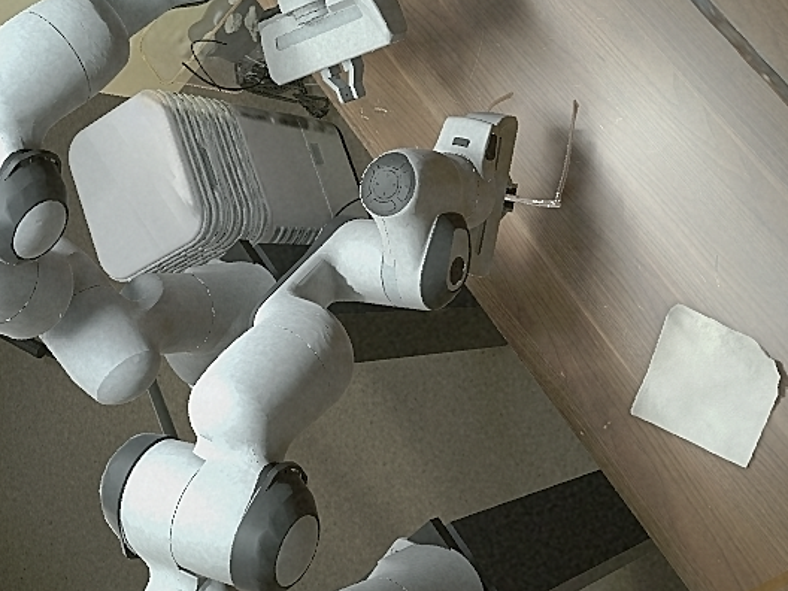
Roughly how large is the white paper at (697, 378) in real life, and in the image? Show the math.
Real size ≈ 15.3 cm
Endpoints: (652, 357), (769, 413)
Size in pixels = √((769 - 652)² + (413 - 357)²) = 130 px
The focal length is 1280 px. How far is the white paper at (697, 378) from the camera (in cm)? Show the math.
Distance = focal length · real size / size in pixels = 1280 · 15.3 / 130 = 150.6 cm
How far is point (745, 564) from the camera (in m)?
1.516
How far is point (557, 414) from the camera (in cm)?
258.7
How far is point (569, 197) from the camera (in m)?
1.637
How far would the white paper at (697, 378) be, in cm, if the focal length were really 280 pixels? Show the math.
Distance = focal length · real size / size in pixels = 280 · 15.3 / 130 = 33.0 cm
